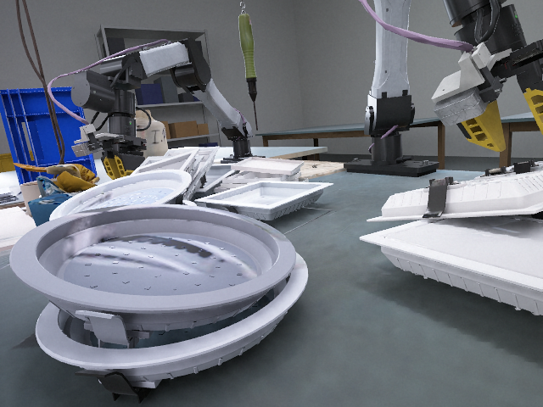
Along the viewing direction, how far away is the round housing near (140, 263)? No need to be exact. 24 centimetres
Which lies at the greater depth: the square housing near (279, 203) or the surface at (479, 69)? the square housing near (279, 203)
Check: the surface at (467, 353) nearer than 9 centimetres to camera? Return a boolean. false
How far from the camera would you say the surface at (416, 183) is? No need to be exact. 61 centimetres
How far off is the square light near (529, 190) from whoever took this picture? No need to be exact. 26 centimetres
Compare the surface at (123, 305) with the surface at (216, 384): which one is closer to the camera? the surface at (123, 305)
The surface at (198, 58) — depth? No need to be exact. 95 centimetres
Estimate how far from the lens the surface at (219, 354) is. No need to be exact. 18 centimetres
